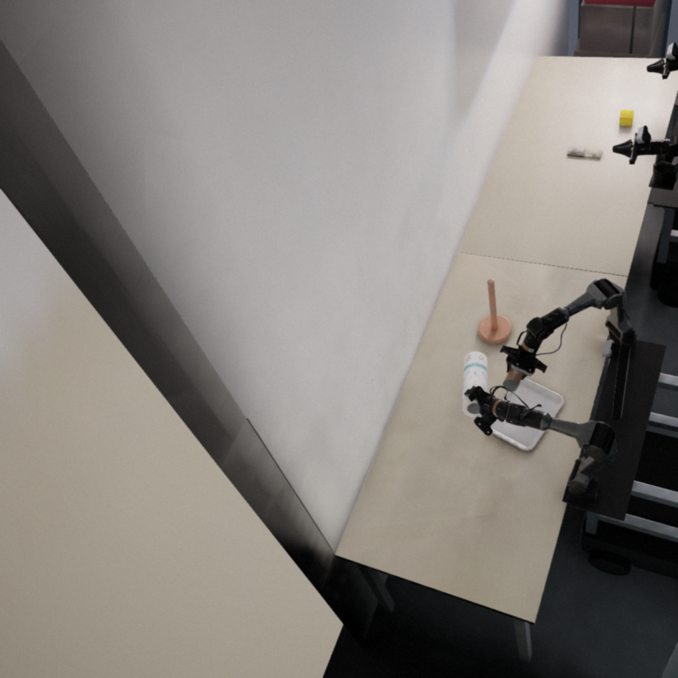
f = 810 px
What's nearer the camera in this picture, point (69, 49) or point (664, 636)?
Point (69, 49)
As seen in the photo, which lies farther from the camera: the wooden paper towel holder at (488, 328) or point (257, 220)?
The wooden paper towel holder at (488, 328)
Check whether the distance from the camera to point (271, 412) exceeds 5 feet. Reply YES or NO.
YES
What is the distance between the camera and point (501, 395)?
Approx. 10.0 feet
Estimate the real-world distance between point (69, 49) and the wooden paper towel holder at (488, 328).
Approx. 7.3 feet
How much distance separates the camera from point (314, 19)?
Approx. 6.4 feet
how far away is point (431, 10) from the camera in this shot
Approx. 8.7 feet
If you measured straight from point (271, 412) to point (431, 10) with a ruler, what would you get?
Approx. 4.7 feet
